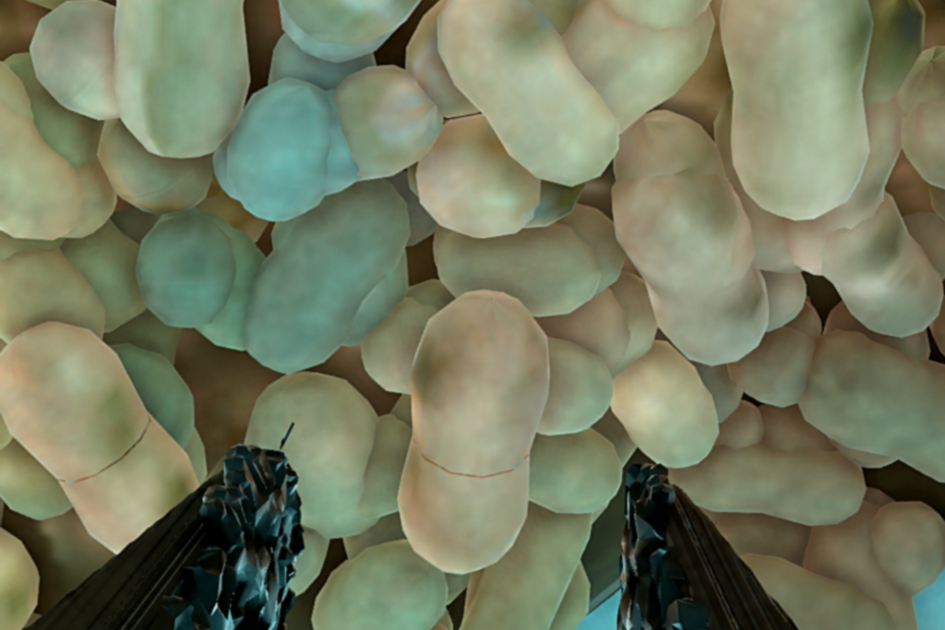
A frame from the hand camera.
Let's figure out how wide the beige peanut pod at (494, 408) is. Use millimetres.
14
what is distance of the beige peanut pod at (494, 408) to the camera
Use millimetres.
116
